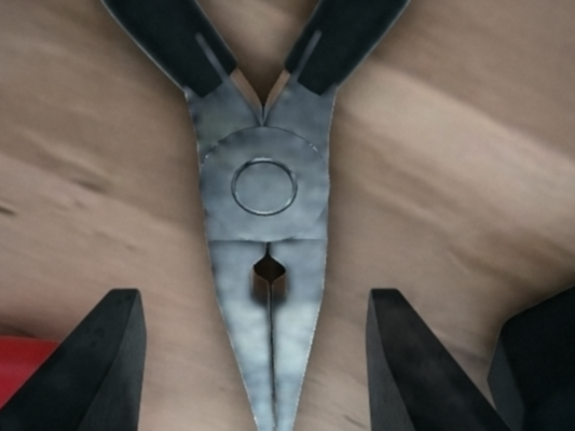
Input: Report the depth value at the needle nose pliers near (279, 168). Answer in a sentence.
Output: It's about 115 mm away.
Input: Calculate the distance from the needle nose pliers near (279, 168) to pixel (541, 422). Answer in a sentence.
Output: I get 60 mm.
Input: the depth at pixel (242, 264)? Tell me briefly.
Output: Close to 125 mm.
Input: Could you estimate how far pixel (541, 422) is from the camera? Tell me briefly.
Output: Close to 124 mm.
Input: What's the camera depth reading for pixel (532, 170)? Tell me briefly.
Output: Roughly 129 mm from the viewpoint.
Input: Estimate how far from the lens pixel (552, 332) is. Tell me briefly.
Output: 133 mm from the camera.
